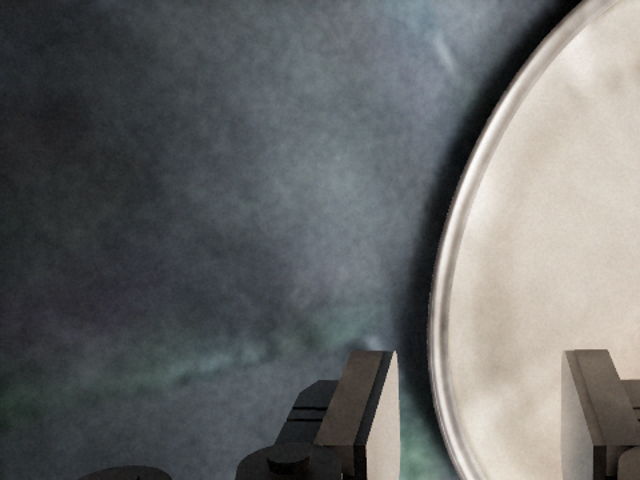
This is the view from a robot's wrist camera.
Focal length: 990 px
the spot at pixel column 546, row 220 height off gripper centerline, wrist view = Up by 20 mm
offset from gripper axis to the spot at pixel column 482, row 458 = Right by 1 mm / down by 26 mm
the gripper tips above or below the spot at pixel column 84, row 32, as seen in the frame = Below
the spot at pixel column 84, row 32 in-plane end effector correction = Left by 62 mm / up by 58 mm
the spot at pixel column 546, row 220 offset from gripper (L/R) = Right by 13 mm
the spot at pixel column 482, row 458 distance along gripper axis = 40 mm
